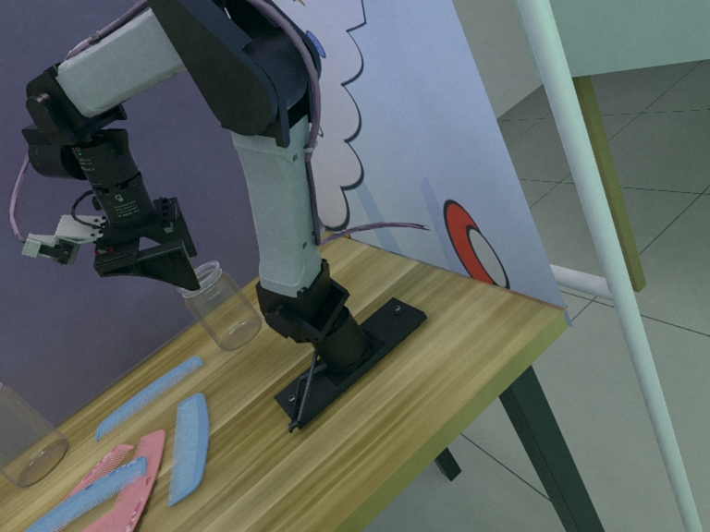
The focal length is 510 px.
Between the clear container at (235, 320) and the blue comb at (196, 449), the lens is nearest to the blue comb.
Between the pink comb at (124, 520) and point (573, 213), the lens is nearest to the pink comb at (124, 520).
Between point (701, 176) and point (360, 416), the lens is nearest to point (360, 416).
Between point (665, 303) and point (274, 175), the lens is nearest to point (274, 175).
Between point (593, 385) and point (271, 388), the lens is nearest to point (271, 388).
